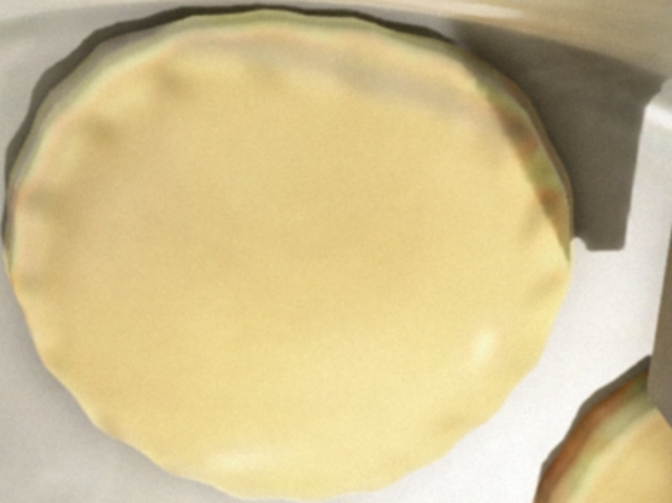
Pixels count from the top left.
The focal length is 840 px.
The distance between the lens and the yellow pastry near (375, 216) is 7.6 centimetres.
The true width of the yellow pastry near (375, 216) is 5.5 centimetres.
